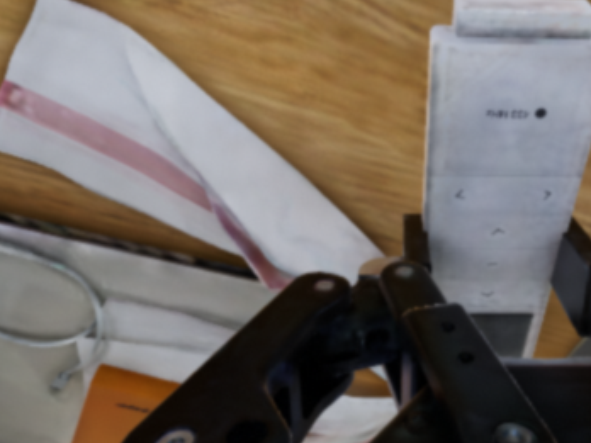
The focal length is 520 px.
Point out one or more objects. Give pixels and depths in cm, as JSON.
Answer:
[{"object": "white striped cloth", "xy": [104, 73], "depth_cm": 26.4}, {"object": "grey laptop", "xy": [204, 299], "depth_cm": 35.0}, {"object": "white remote control", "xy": [529, 102], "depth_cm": 11.6}]

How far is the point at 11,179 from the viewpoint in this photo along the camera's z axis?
32.5 centimetres

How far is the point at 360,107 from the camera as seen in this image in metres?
0.257

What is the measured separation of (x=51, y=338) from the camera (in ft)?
1.302

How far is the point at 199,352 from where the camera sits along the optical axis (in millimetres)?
375

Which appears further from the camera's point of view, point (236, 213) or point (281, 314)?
point (236, 213)

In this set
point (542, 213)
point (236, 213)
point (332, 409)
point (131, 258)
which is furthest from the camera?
point (332, 409)

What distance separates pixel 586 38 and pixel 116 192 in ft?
0.852

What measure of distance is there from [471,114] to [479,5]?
26 mm

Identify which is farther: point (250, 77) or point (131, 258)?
point (131, 258)

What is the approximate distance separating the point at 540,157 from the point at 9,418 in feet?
1.556

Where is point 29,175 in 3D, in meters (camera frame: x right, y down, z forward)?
(-0.136, -0.027, 0.322)

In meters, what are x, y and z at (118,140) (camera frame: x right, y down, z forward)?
(-0.082, -0.041, 0.280)

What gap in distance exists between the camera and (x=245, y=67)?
0.254m

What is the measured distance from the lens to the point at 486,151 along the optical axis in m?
0.127

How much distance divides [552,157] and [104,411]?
0.375 metres

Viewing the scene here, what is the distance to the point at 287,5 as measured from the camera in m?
0.231

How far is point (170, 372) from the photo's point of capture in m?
0.388
